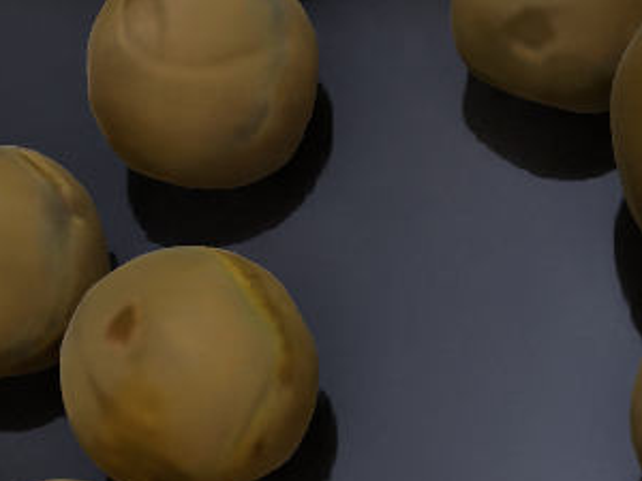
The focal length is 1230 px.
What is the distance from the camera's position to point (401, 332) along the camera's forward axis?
156mm

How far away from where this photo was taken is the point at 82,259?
6.35 inches

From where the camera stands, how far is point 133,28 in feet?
0.525

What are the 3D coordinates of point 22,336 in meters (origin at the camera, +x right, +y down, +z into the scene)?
(-0.038, 0.012, 0.158)

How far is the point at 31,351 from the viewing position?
0.159 m

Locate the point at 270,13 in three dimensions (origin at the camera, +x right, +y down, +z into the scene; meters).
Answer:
(-0.007, -0.029, 0.161)

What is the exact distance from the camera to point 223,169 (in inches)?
6.47

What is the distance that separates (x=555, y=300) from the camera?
151 millimetres

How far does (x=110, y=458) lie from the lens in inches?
5.37

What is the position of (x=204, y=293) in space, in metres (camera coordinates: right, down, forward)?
(-0.013, 0.006, 0.133)

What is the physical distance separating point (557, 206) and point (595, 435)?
0.106ft

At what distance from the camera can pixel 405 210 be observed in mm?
166

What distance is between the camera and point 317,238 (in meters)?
0.170

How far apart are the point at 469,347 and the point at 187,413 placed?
39 mm
